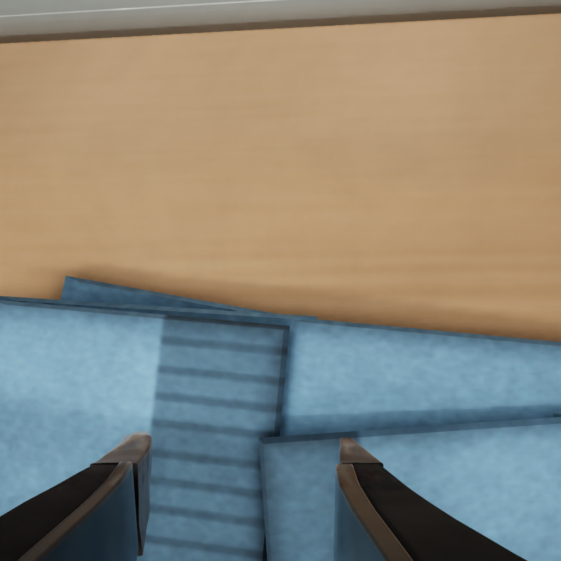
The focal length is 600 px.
<question>Quick one: depth of point (205, 392) in cm? Return JSON.</question>
<answer>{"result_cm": 15.3}</answer>
<question>Quick one: depth of point (395, 225) in cm? Return JSON.</question>
<answer>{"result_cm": 17.0}</answer>
<question>Quick one: depth of point (260, 444) in cm? Return JSON.</question>
<answer>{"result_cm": 14.7}</answer>
